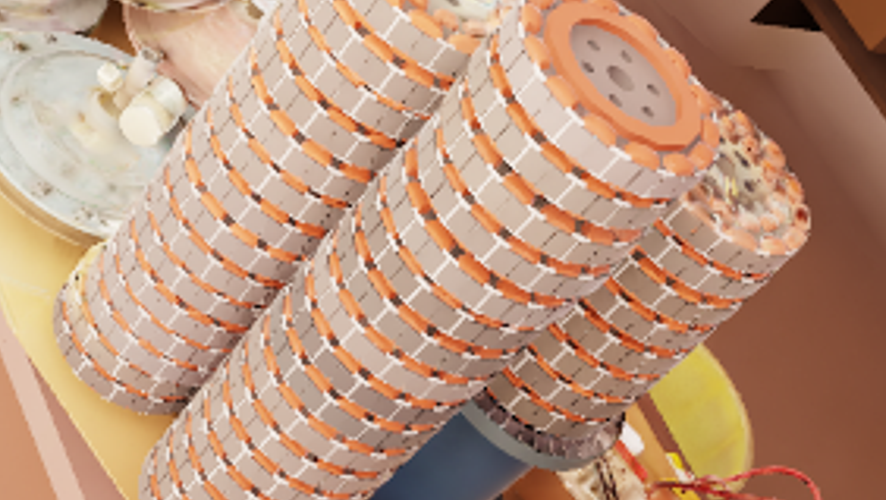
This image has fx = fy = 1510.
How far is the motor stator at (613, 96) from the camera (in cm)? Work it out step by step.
Physical size ≈ 11.7 cm
Endpoints: (518, 1), (698, 182)
Size in pixels = sqrt((698 - 518)^2 + (182 - 1)^2) = 255 px
Depth = focal length * physical size / size in pixels = 1510 * 11.7 / 255 = 69.3 cm
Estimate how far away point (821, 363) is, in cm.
300.6
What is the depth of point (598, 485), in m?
1.129
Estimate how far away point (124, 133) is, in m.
1.028
